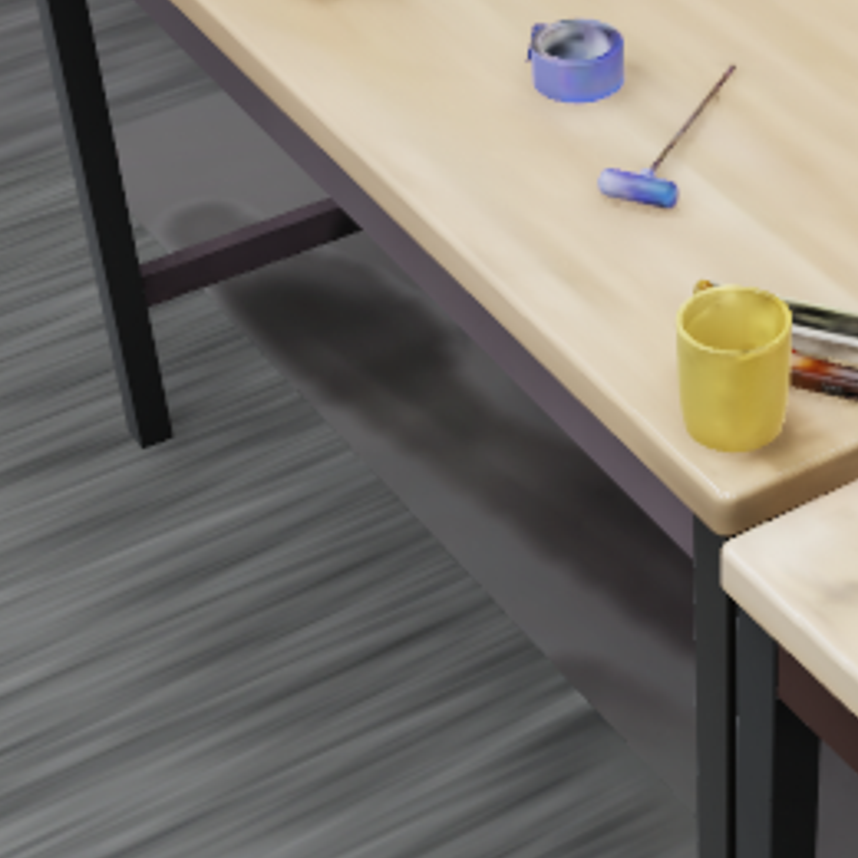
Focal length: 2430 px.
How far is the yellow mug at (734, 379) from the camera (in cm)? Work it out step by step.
Physical span: about 12.7 cm
Edges: (734, 284), (734, 451)
Apparent span = 451 - 284 = 167 px
Depth = focal length * physical span / apparent span = 2430 * 12.7 / 167 = 184.8 cm
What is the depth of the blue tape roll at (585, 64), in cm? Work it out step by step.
Physical span: about 9.2 cm
Edges: (524, 61), (622, 61)
Apparent span = 622 - 524 = 98 px
Depth = focal length * physical span / apparent span = 2430 * 9.2 / 98 = 228.1 cm
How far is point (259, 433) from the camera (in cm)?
339.0
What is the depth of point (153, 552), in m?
3.211
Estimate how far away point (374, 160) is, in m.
2.176
